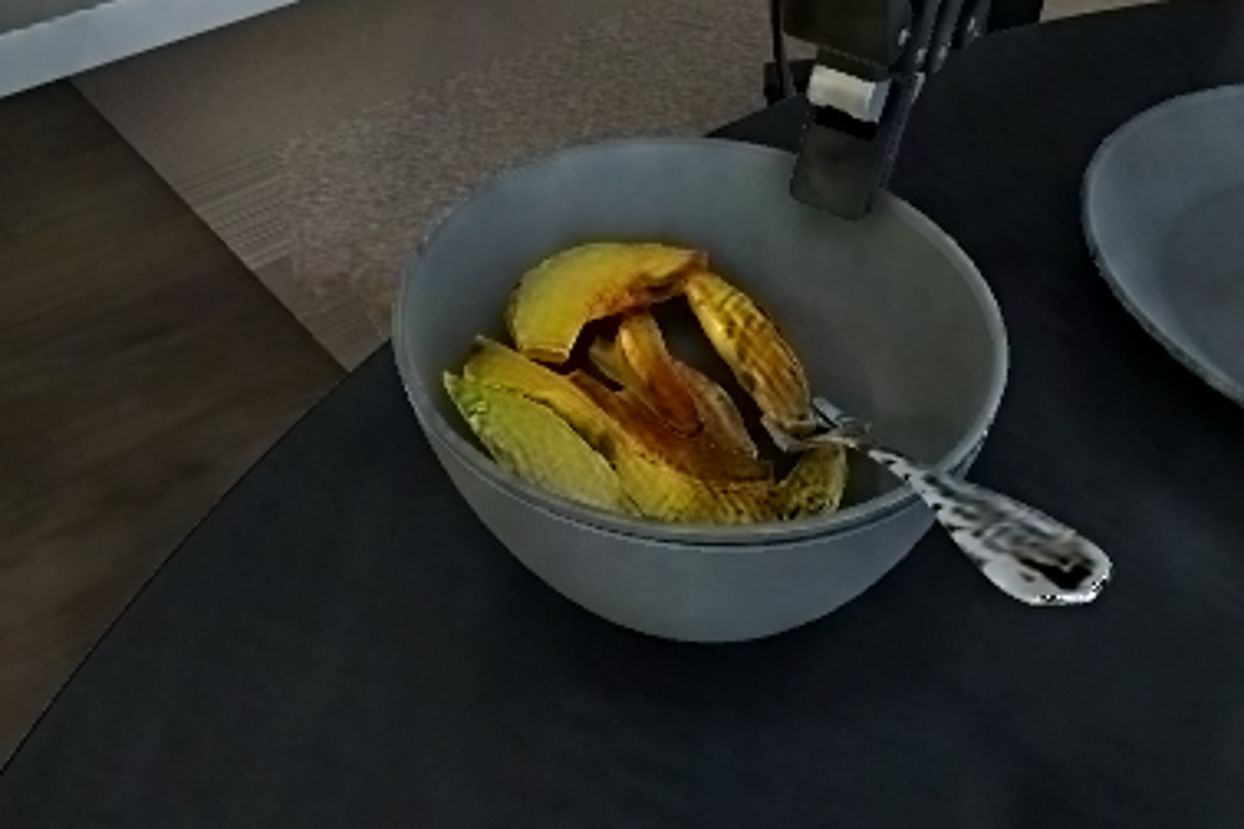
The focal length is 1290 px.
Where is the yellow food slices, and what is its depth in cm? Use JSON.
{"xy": [699, 472], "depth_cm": 30.8}
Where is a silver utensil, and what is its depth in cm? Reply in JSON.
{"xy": [998, 541], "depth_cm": 22.1}
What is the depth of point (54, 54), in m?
1.907
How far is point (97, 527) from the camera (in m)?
1.305
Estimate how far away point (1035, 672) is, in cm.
31.4
